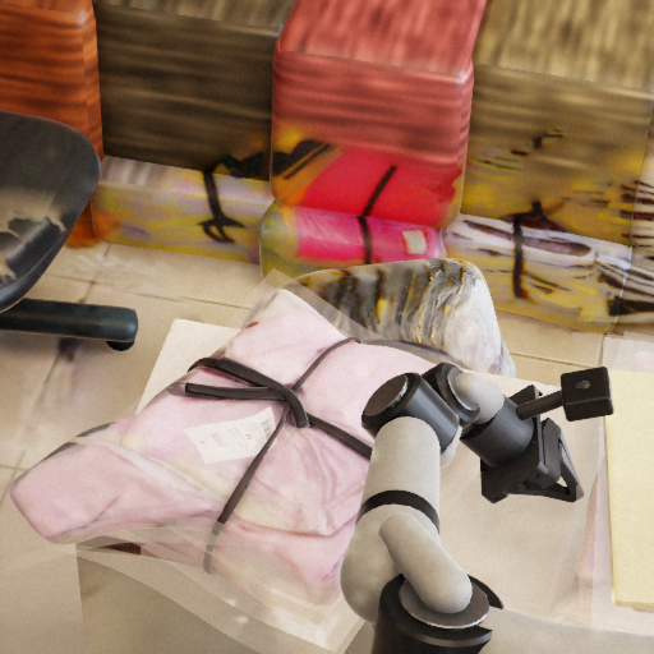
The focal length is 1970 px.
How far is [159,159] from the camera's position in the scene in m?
3.145

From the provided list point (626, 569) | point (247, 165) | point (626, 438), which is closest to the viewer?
point (626, 569)

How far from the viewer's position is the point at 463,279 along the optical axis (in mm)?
2199

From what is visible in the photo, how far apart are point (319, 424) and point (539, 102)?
4.056ft

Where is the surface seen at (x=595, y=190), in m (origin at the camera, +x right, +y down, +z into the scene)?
(0.406, -0.205, 2.974)

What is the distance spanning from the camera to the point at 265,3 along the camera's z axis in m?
2.969

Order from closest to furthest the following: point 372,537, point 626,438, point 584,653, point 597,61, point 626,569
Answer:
1. point 584,653
2. point 372,537
3. point 626,569
4. point 626,438
5. point 597,61

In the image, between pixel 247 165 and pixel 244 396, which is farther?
pixel 247 165

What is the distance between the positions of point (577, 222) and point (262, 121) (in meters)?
0.511

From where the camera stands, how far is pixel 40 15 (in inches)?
116.72

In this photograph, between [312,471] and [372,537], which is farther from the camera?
[312,471]

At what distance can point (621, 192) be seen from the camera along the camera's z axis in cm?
296.4

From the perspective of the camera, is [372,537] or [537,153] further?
[537,153]

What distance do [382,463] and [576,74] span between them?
1.458 m

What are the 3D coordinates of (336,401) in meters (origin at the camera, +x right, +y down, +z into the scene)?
(0.009, 0.068, 1.804)

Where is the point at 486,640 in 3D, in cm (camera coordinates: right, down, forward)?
(10.8, 21.3, 133.7)

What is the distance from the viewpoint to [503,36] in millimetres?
2918

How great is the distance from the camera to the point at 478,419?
5.579ft

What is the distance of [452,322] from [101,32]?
3.468 ft

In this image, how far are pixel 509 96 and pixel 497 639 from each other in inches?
65.35

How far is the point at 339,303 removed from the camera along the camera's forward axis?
2236mm

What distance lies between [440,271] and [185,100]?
0.951 m

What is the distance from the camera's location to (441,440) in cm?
160.1
